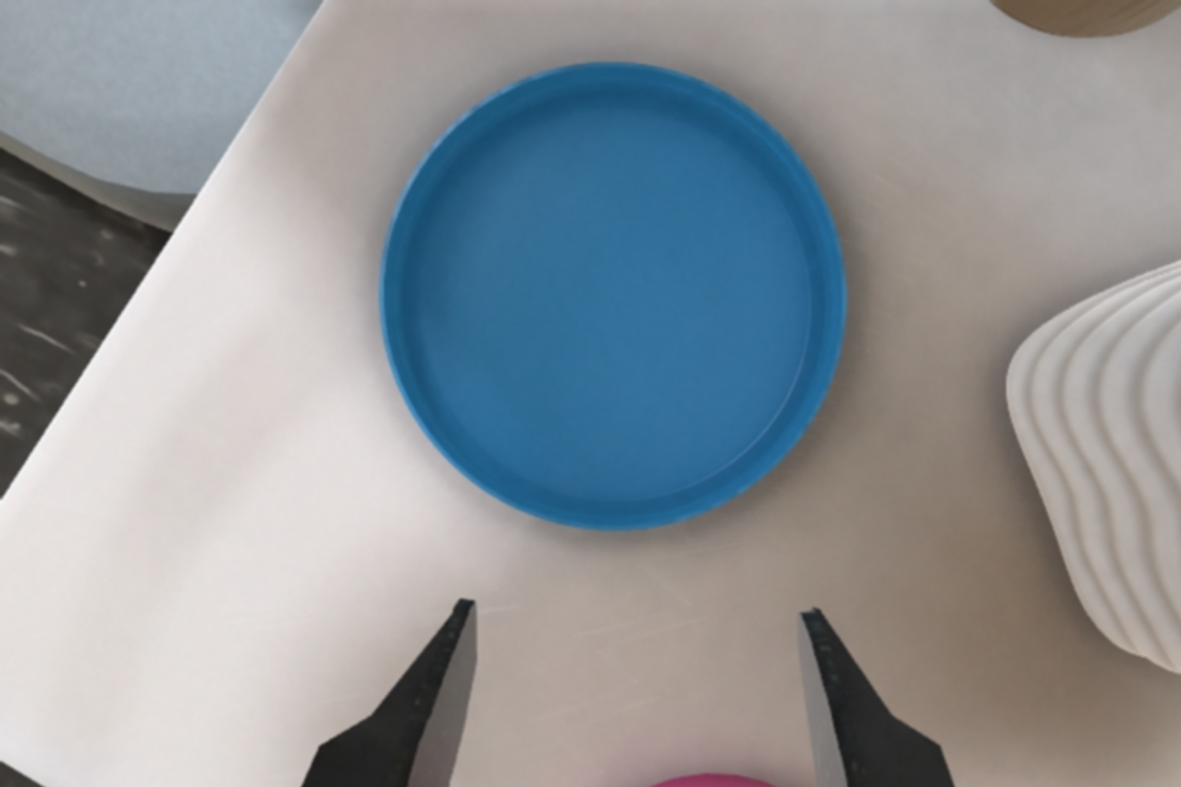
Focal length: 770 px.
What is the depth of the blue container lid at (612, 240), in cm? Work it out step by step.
Physical size ~ 13.7 cm
Edges: (612, 62), (612, 531)
Size in the image = 531 - 62 = 469 px
Depth = focal length * physical size / size in the image = 770 * 13.7 / 469 = 22.5 cm
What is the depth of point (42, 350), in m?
0.66
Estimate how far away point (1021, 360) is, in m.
0.23
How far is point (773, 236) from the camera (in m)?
0.24
